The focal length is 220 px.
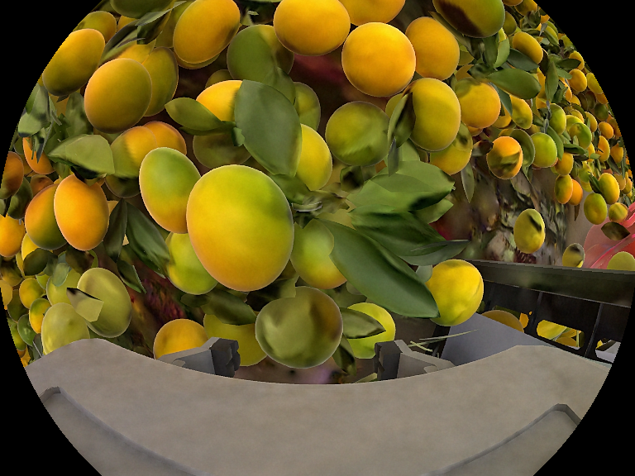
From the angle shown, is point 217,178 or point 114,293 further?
point 114,293

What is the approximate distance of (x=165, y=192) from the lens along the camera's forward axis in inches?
3.45

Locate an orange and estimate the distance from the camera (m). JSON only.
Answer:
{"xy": [309, 315], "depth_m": 0.113}

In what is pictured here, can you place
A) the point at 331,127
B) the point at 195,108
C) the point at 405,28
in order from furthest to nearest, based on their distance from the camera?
the point at 405,28 > the point at 331,127 > the point at 195,108

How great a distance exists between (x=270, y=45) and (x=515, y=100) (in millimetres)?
278

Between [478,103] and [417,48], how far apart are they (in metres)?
0.073

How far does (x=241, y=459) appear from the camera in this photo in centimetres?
2.6

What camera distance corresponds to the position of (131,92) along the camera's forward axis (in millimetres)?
76

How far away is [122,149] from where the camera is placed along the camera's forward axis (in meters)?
0.094

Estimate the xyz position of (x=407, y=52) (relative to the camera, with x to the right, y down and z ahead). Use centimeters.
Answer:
(5.4, -11.2, 9.3)

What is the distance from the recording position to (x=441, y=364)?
7.1cm

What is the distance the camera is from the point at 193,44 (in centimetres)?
9.0

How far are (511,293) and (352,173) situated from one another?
194 millimetres

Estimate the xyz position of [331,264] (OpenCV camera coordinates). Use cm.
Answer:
(0.7, 1.5, 11.9)

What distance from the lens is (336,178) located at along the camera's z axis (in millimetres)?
242

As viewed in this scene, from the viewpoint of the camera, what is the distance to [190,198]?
0.085 metres

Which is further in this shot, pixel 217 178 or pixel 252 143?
pixel 252 143

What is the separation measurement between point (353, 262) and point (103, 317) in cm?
19.3
